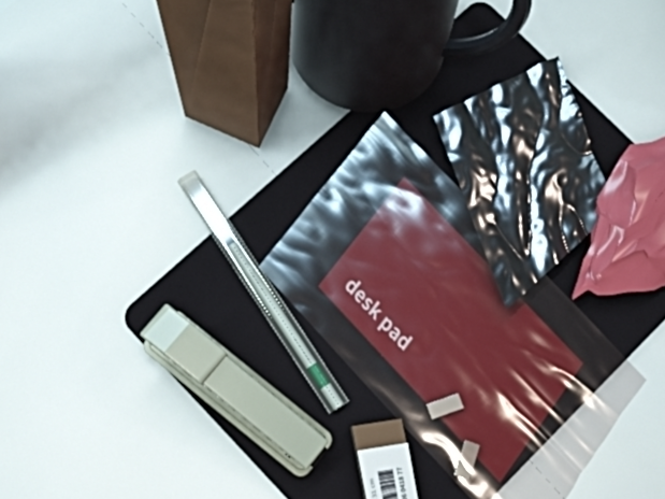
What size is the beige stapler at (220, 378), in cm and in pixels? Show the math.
Actual span: about 14.9 cm
Edge pixels: (150, 321), (320, 460)
Apparent span = sqrt((320 - 150)^2 + (460 - 321)^2) = 220 px
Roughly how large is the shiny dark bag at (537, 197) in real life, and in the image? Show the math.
Actual span: about 14.7 cm
Edge pixels: (496, 86), (561, 259)
Apparent span = sqrt((561 - 496)^2 + (259 - 86)^2) = 185 px
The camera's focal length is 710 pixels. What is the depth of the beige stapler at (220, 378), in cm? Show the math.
Depth = focal length * actual span / apparent span = 710 * 14.9 / 220 = 48.1 cm
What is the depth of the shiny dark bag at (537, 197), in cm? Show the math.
Depth = focal length * actual span / apparent span = 710 * 14.7 / 185 = 56.4 cm
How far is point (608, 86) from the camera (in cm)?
59.0
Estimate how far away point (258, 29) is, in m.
0.42
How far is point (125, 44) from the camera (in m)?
0.57
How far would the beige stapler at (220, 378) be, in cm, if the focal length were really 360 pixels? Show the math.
Depth = focal length * actual span / apparent span = 360 * 14.9 / 220 = 24.4 cm
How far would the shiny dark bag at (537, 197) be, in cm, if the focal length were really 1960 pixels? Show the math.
Depth = focal length * actual span / apparent span = 1960 * 14.7 / 185 = 155.7 cm
